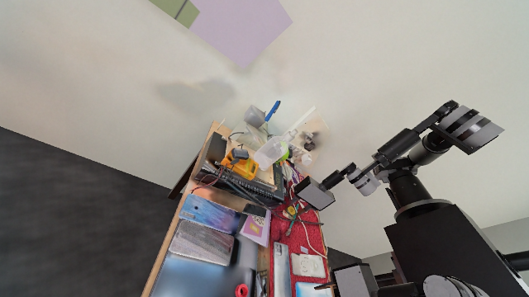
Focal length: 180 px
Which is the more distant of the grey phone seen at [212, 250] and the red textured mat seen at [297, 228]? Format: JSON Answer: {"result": "red textured mat"}
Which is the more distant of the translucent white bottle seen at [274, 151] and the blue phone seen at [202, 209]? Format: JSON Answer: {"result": "translucent white bottle"}
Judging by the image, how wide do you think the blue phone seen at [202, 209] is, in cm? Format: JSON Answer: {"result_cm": 7.5}
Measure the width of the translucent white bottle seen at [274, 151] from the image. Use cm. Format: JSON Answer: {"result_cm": 7.6}
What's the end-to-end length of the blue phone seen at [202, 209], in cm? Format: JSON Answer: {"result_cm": 18.5}
